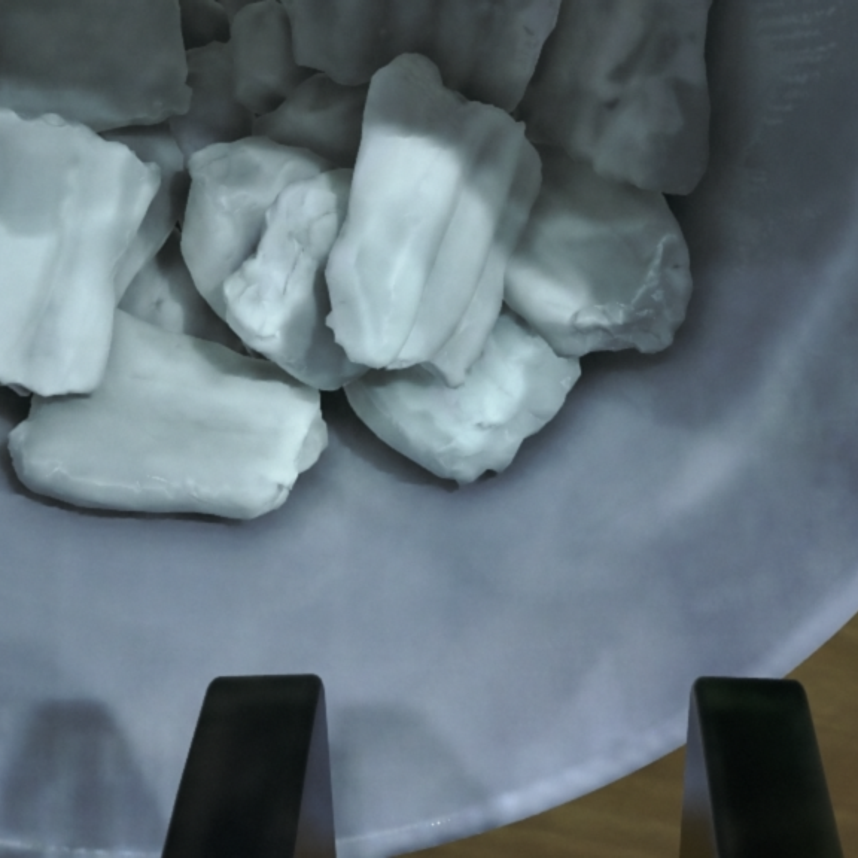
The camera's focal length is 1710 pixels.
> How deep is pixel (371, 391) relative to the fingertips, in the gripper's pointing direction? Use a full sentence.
The forward distance from the fingertips along the gripper's pointing direction to pixel (371, 391) is 76 mm.
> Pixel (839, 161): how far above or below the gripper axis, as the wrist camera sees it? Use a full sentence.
Seen from the wrist camera, pixel (839, 161) sits off the gripper axis vertically, at 19 mm up.
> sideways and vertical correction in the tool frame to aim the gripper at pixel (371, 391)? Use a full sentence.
To center pixel (371, 391) on the tool axis, the gripper moves 15 mm left and 13 mm down.
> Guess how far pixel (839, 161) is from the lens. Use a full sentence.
The camera sees pixel (839, 161) at a depth of 158 mm.
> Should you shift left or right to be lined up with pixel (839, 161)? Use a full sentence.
To line up with pixel (839, 161), the gripper must shift right.
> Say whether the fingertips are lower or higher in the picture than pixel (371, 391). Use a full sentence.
In the picture, the fingertips appear lower than pixel (371, 391).
